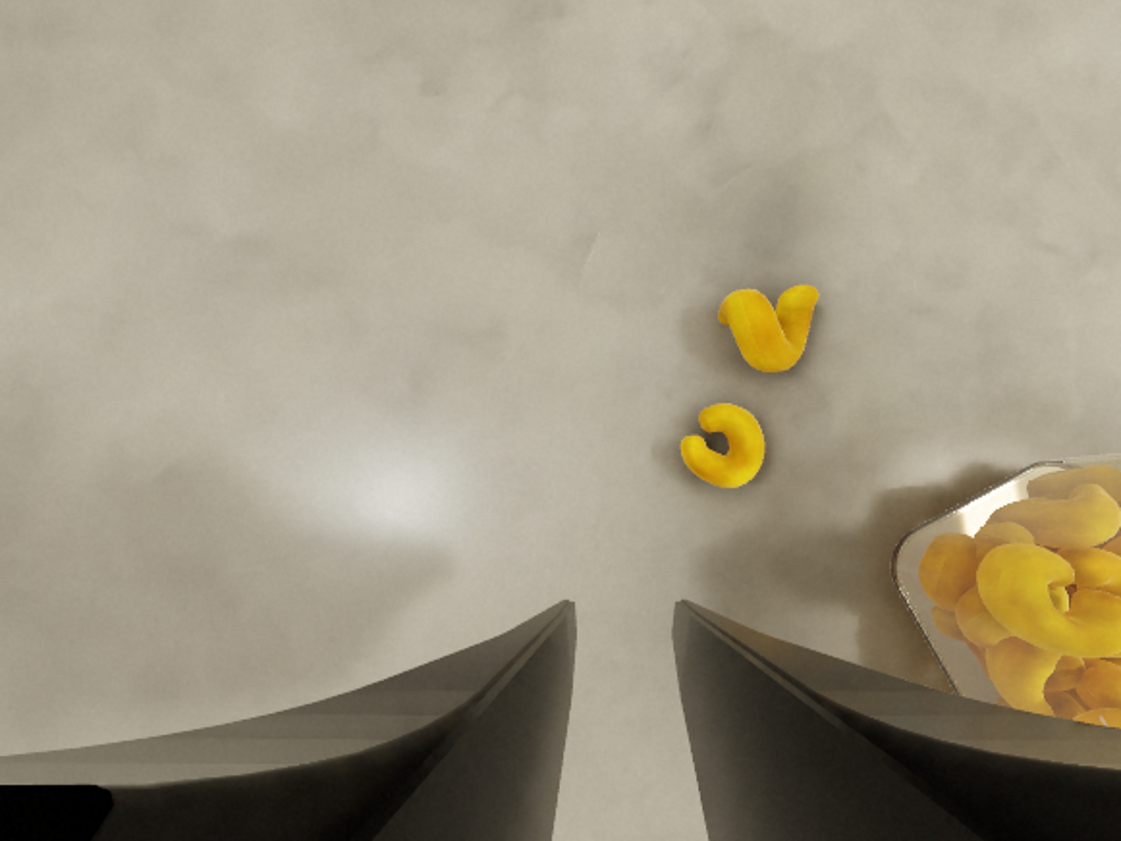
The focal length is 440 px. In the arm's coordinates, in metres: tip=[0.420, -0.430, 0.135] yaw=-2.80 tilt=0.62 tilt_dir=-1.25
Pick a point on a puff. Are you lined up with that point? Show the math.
Puff: pixel (790, 325)
Spot straight below the gripper: (616, 558)
Offset right in the image ≈ 0.070 m
Offset up in the image ≈ 0.094 m
Image right, in the arm's axes = (cos(yaw), sin(yaw)) = (cos(-2.80), sin(-2.80)) = (-0.942, -0.335)
Image up, in the arm's axes = (-sin(yaw), cos(yaw)) = (0.335, -0.942)
Move = offset right × image right + offset up × image up = 0.070 × (-0.942, -0.335) + 0.094 × (0.335, -0.942) = (-0.034, -0.112) m
Goal = tip + move = (0.420, -0.430) + (-0.034, -0.112) = (0.386, -0.542) m
Distance to move = √((-0.034)² + (-0.112)²) = 0.117 m
Lined up (within 0.02 m)? 0.117 ≥ 0.02, so no
